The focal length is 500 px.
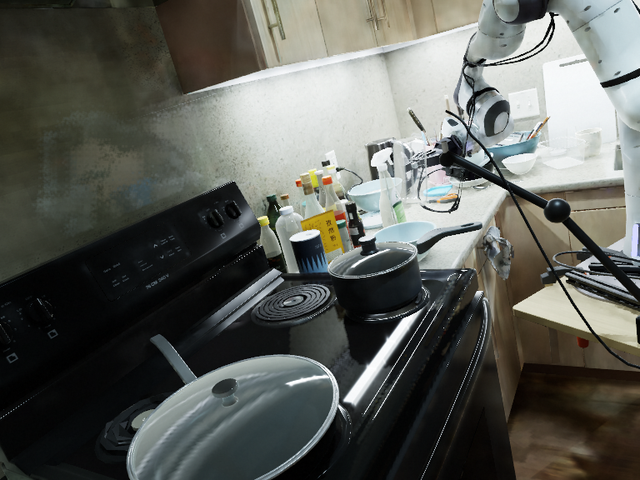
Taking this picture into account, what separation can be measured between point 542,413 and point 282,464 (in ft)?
5.416

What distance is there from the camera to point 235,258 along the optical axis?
1.321m

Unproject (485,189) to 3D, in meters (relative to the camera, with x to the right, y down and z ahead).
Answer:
(0.619, -0.189, 1.857)

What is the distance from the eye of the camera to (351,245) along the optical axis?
1587mm

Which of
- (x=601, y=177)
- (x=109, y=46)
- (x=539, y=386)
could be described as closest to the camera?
(x=109, y=46)

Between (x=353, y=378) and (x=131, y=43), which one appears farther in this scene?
(x=131, y=43)

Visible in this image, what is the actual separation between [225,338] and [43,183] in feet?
1.625

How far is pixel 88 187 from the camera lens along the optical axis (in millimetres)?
1095

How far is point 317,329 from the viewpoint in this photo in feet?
3.391

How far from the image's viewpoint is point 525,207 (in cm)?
180.2

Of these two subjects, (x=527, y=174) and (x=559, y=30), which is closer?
(x=527, y=174)

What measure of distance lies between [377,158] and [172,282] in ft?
2.480

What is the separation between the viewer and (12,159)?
3.165 feet

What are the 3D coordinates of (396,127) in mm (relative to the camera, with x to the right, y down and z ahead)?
(386, -567, 2510)

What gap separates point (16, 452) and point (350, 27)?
1380 mm

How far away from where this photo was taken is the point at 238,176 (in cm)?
150.9

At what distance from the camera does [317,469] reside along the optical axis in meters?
0.655
